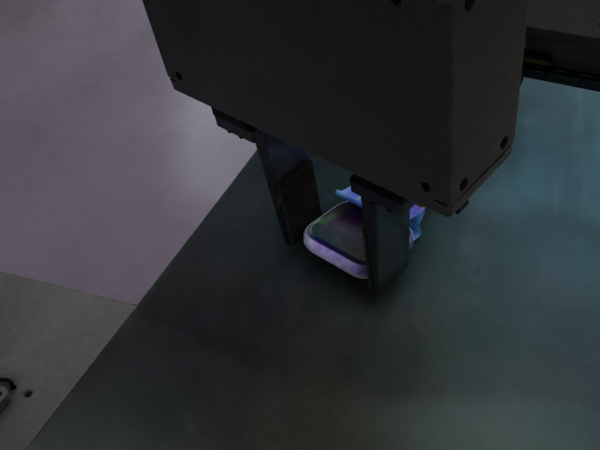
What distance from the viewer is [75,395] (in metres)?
0.290

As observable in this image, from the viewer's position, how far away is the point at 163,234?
1579mm

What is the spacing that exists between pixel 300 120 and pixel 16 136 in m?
1.890

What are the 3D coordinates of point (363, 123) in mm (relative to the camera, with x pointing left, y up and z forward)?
(-22, 36, 234)

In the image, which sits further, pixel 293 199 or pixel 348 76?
pixel 293 199

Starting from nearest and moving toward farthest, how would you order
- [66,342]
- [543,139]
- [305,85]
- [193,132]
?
[305,85], [543,139], [66,342], [193,132]

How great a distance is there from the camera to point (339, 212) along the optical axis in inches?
14.26

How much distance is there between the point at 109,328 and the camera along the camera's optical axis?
2.979 feet

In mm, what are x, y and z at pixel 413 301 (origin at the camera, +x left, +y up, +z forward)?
(-57, -38, 332)

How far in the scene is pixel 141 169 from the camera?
1.802m

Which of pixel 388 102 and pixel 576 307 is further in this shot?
pixel 576 307

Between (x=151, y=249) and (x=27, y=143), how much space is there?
64.1 centimetres

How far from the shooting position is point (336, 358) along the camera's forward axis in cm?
30.4

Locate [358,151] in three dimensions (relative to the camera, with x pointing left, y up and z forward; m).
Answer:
(-0.022, 0.027, 0.247)

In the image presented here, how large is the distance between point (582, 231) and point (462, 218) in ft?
0.220

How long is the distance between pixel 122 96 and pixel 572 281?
197.7 centimetres

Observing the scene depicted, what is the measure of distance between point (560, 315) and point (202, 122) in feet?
5.772

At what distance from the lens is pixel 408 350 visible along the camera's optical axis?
307 mm

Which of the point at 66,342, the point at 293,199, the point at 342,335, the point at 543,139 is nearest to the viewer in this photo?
the point at 342,335

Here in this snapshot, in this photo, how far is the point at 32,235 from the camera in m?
1.583

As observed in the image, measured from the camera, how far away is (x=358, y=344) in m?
0.310

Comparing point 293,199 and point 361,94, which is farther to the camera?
point 293,199

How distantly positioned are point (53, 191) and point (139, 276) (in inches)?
16.95
